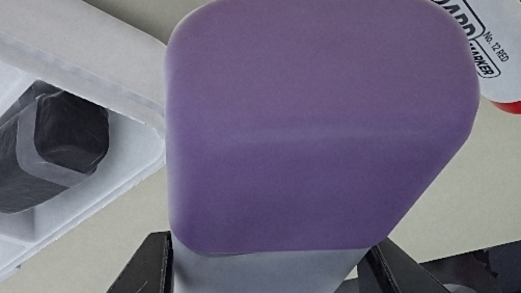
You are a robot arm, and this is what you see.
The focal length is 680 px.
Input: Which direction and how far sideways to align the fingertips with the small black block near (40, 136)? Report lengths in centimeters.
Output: 4.1 centimeters to the left.
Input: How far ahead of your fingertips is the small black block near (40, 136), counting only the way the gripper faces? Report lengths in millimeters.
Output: 38 millimeters.
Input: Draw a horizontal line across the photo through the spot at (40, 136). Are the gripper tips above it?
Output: No.
